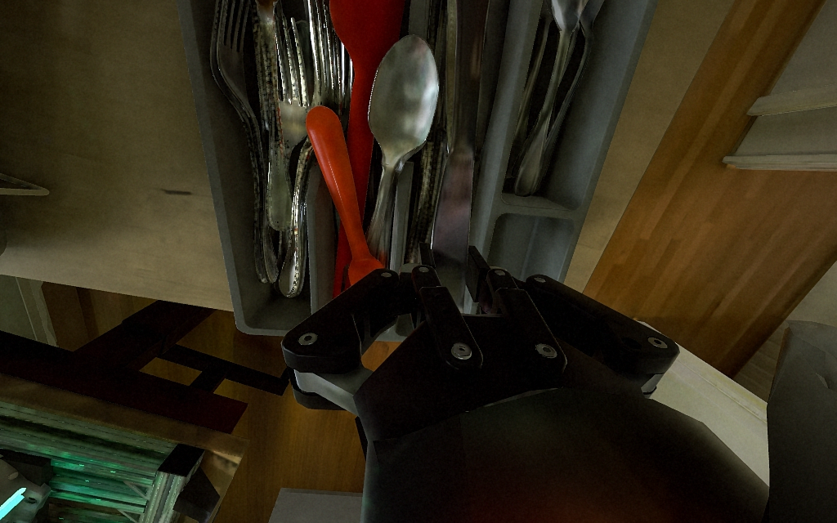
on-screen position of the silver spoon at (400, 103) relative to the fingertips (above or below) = Above.
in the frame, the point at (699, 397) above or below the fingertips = Below.
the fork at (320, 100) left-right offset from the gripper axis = Left 8.2 centimeters.
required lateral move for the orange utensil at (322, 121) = Left.
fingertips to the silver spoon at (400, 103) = Left 2.8 centimeters / up 9.2 centimeters / forward 4.1 centimeters.
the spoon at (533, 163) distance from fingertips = 10.2 centimeters.
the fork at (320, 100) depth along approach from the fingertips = 5.3 centimeters.
